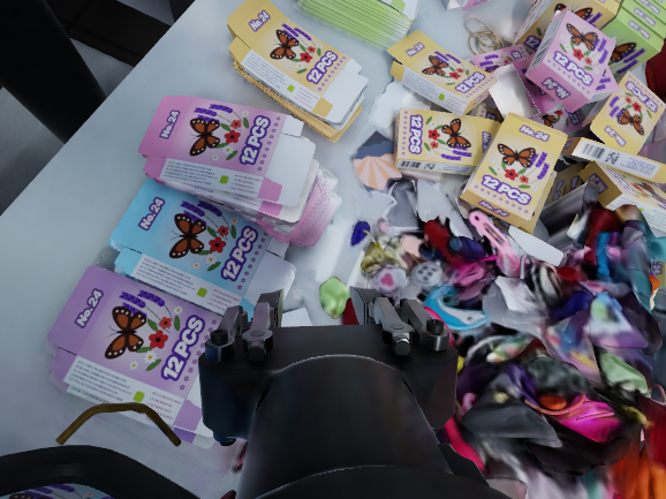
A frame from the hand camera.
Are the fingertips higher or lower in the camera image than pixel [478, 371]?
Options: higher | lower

higher

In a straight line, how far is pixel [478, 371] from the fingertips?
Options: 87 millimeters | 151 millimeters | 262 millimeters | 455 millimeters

151 millimeters

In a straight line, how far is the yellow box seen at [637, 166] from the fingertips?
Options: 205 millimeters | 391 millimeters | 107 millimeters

391 millimeters

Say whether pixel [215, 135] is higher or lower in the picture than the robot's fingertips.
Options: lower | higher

higher

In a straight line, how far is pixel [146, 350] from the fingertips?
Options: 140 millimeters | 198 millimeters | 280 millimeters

140 millimeters

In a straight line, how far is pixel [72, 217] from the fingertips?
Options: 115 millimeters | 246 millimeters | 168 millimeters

246 millimeters

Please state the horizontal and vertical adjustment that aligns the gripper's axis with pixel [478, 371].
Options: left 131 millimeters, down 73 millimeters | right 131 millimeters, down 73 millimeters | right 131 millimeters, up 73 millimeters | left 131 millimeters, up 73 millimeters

right 131 millimeters, down 73 millimeters

